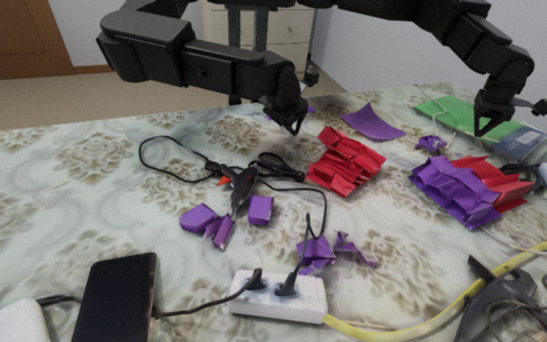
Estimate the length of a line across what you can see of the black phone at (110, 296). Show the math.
Physical size ≈ 9.4 cm
Endpoints: (84, 293), (152, 301)
Size in pixels = √((152 - 84)² + (301 - 293)²) = 68 px
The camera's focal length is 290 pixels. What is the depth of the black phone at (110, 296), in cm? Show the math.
Depth = focal length × physical size / size in pixels = 290 × 9.4 / 68 = 40.1 cm
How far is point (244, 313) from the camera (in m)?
0.404
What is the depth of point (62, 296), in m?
0.405
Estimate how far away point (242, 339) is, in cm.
38.7
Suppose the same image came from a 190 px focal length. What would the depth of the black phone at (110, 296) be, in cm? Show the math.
Depth = focal length × physical size / size in pixels = 190 × 9.4 / 68 = 26.3 cm
